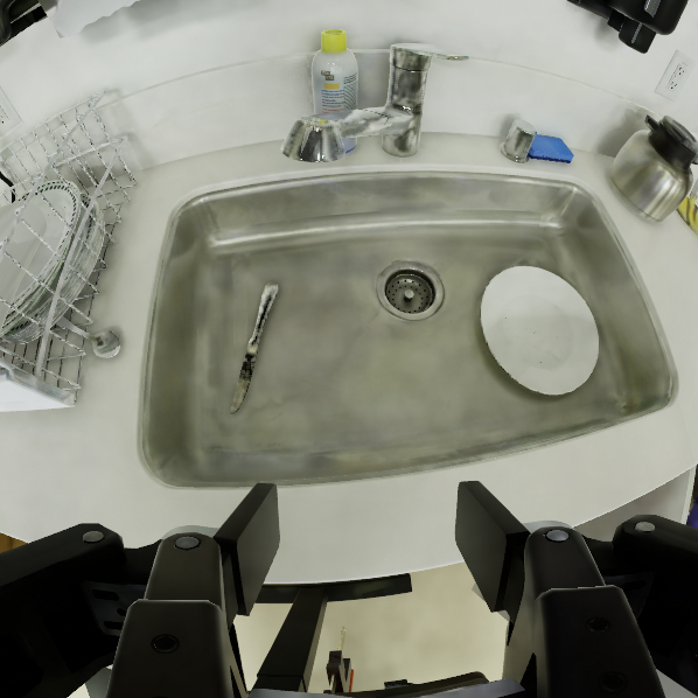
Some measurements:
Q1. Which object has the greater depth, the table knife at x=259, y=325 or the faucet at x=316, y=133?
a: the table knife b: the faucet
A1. a: the table knife

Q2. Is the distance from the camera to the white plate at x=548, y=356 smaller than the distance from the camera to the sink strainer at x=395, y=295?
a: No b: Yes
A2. b: Yes

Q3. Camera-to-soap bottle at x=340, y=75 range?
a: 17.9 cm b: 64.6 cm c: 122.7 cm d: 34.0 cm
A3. d: 34.0 cm

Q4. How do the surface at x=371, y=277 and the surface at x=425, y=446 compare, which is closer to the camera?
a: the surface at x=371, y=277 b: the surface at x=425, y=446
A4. b: the surface at x=425, y=446

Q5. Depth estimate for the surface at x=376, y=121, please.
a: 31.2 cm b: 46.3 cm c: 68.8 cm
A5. a: 31.2 cm

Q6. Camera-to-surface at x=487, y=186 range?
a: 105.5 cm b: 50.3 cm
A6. b: 50.3 cm

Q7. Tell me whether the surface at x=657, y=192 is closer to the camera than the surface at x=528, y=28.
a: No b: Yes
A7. a: No

